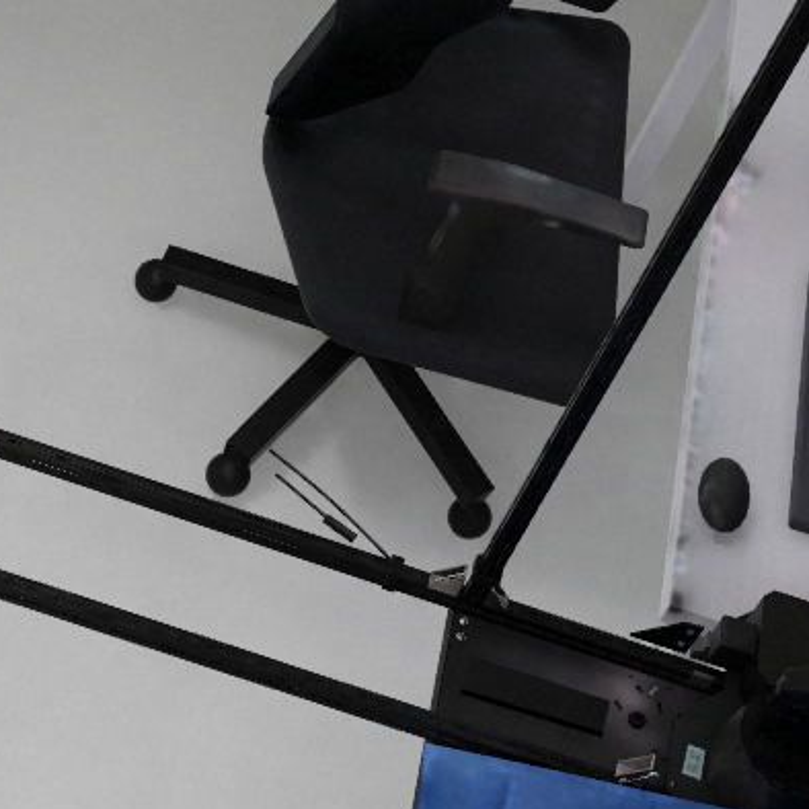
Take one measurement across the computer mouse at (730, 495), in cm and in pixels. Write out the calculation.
Real span ≈ 5.3 cm
Opposite edges: (698, 495), (749, 495)
Apparent span = 749 - 698 = 51 px
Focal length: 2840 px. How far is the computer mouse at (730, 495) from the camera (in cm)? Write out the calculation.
Depth = focal length · real span / apparent span = 2840 · 5.3 / 51 = 295.1 cm
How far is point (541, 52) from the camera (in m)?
3.672
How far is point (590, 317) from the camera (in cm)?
341.8
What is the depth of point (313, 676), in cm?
257.9
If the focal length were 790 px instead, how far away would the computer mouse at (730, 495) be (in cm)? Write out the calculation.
Depth = focal length · real span / apparent span = 790 · 5.3 / 51 = 82.1 cm
